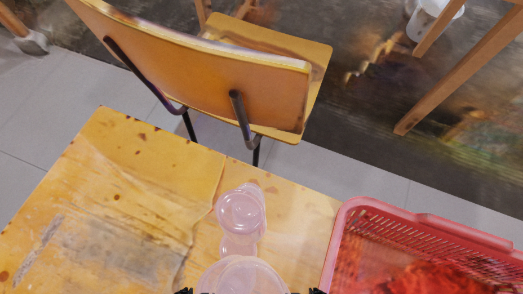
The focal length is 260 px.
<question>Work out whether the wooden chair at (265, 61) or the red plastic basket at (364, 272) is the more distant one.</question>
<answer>red plastic basket</answer>
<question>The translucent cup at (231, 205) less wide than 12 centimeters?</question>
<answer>Yep</answer>
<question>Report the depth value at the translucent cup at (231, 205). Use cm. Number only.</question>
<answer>27.4</answer>
